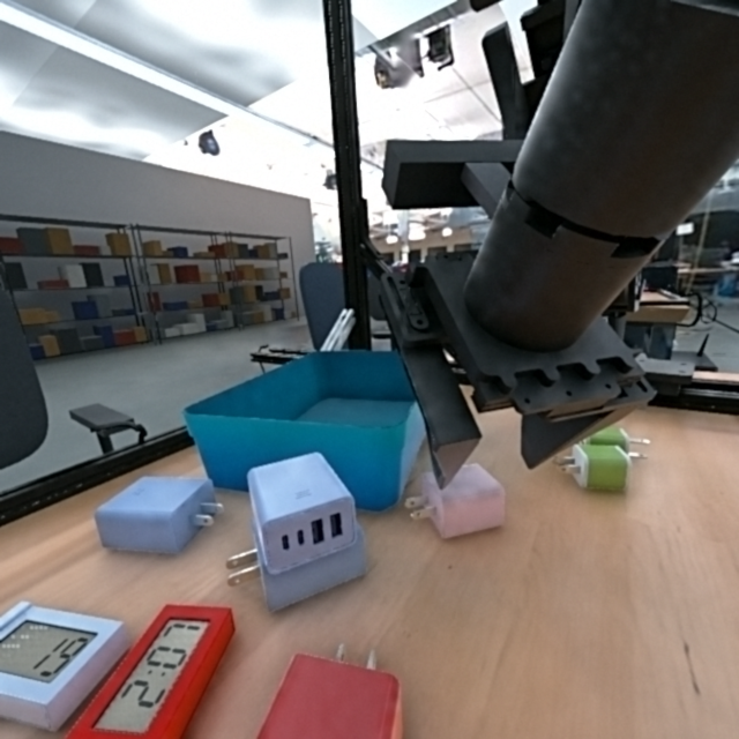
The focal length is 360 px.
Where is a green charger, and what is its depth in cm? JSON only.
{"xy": [612, 472], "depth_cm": 25.6}
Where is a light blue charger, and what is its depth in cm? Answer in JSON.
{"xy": [284, 514], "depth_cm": 16.3}
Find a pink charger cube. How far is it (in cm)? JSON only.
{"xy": [458, 506], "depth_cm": 21.8}
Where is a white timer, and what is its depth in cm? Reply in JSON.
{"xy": [54, 640], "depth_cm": 15.8}
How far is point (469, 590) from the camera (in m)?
0.19
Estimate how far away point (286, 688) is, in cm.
11.8
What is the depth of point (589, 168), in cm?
9.8
